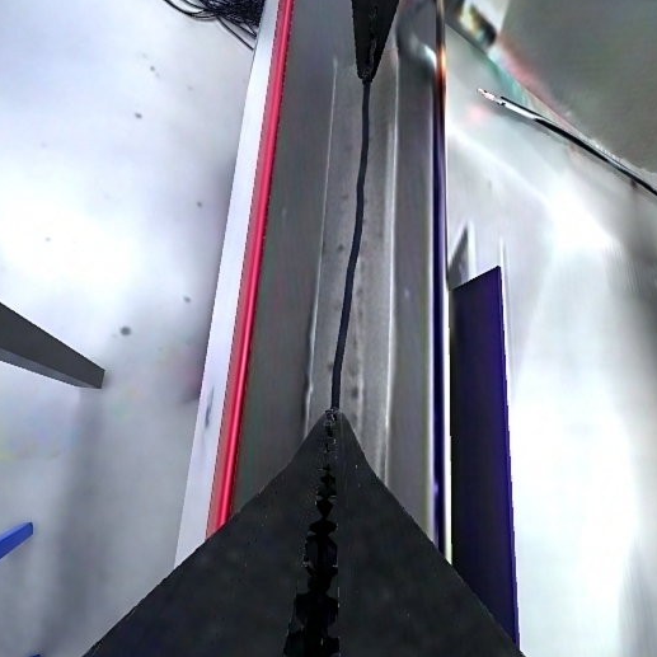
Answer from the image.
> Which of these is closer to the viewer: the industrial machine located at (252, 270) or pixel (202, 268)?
Should be the industrial machine located at (252, 270).
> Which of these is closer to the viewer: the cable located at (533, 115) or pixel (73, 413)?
Should be the cable located at (533, 115).
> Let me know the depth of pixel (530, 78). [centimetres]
It's about 19.3 centimetres away.
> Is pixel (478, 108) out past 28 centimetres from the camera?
no
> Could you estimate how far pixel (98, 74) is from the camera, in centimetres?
Looks like 89.4 centimetres.
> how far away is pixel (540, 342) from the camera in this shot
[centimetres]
Approximately 14.0 centimetres.
